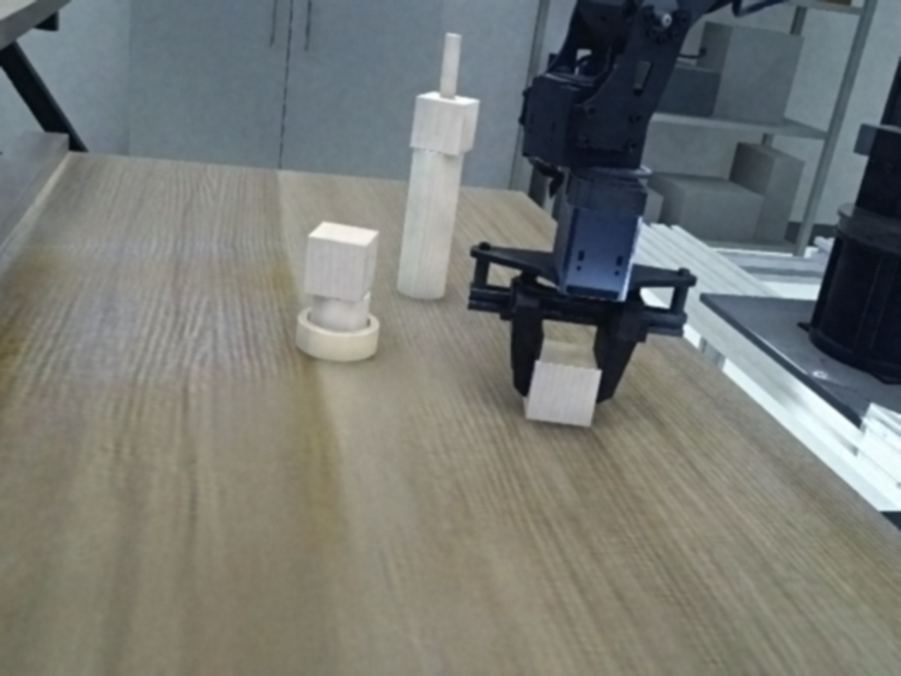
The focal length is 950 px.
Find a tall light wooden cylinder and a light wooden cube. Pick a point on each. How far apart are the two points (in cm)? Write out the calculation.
Tall light wooden cylinder: pixel (428, 247), depth: about 56.6 cm
Light wooden cube: pixel (569, 390), depth: about 43.9 cm
Gap across the image: about 10.4 cm
Depth gap = 56.6 - 43.9 = 12.7 cm
Total distance = sqrt(gap across the image^2 + depth gap^2) = sqrt(10.4^2 + 12.7^2) = 16.4 cm
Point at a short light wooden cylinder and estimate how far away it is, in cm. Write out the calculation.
Pixel: (337, 320)
Opposite edges: (311, 314), (368, 310)
Apparent size = sqrt((368 - 311)^2 + (314 - 310)^2) = 57 px
Physical size: about 2.9 cm
Distance from the camera = focal length * physical size / apparent size = 950 * 2.9 / 57 = 48.3 cm
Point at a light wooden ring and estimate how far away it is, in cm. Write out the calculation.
Pixel: (328, 338)
Opposite edges: (297, 331), (376, 339)
Apparent size = sqrt((376 - 297)^2 + (339 - 331)^2) = 79 px
Physical size: about 4.0 cm
Distance from the camera = focal length * physical size / apparent size = 950 * 4.0 / 79 = 48.1 cm
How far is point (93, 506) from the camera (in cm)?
33.3
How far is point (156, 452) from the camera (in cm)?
37.2
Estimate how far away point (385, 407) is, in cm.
43.7
